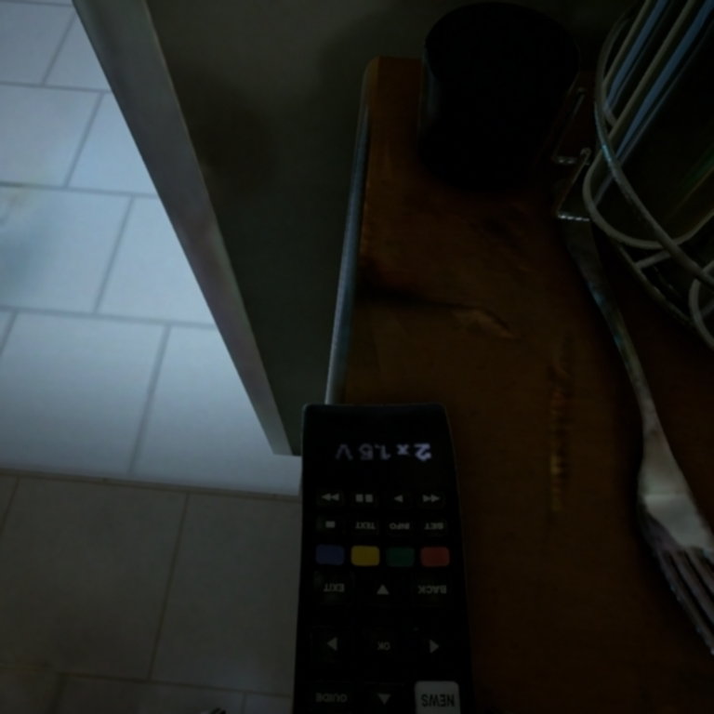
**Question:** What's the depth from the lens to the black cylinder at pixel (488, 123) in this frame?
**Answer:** Approximately 7.8 inches.

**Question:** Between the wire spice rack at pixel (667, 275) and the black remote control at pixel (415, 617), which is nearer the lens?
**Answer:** I'd say the black remote control.

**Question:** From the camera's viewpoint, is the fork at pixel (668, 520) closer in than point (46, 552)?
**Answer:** Yep.

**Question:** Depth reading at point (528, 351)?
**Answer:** I'd say 7.9 inches.

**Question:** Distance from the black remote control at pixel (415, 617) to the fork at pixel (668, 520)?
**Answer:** 3.5 inches

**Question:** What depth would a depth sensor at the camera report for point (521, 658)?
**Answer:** Maybe 6.2 inches.

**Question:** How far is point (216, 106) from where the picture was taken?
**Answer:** About 13.3 inches.

